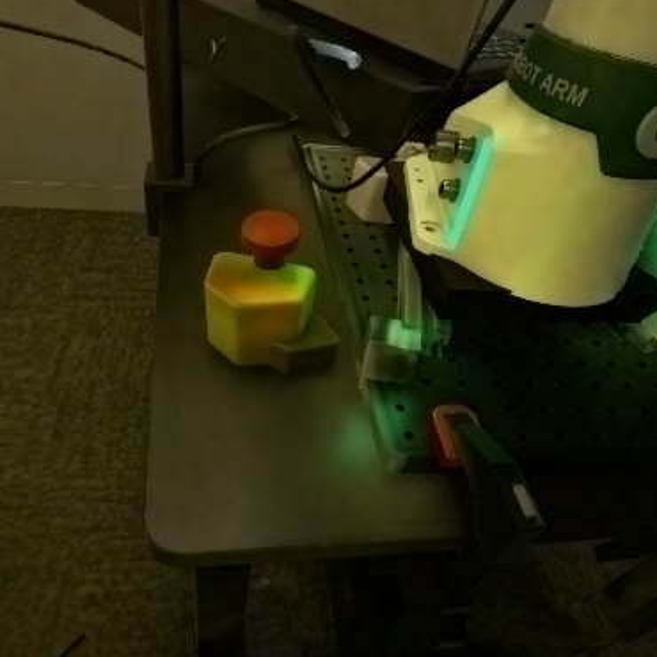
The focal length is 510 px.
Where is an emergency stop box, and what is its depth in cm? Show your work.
Location: (247, 290)
Opposite edges: (208, 319), (315, 282)
Size in pixels = √((315 - 208)² + (319 - 282)²) = 113 px
Real size ≈ 8.0 cm
Distance = focal length · real size / size in pixels = 510 · 8.0 / 113 = 36.1 cm
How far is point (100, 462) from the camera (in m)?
1.275
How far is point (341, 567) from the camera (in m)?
1.023
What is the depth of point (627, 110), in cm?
27.7
